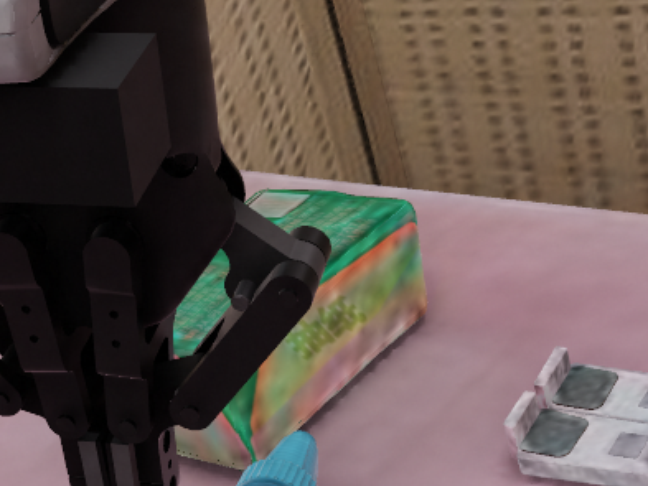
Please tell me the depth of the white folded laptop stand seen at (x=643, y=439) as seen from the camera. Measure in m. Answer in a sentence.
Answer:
From the lens, the white folded laptop stand seen at (x=643, y=439) is about 0.573 m away.
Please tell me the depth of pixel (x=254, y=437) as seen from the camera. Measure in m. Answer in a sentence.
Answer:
From the lens, pixel (x=254, y=437) is about 0.625 m away.
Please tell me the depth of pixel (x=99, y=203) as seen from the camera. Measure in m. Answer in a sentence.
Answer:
From the lens, pixel (x=99, y=203) is about 0.301 m away.
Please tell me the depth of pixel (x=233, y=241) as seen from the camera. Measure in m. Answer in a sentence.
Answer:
From the lens, pixel (x=233, y=241) is about 0.388 m away.
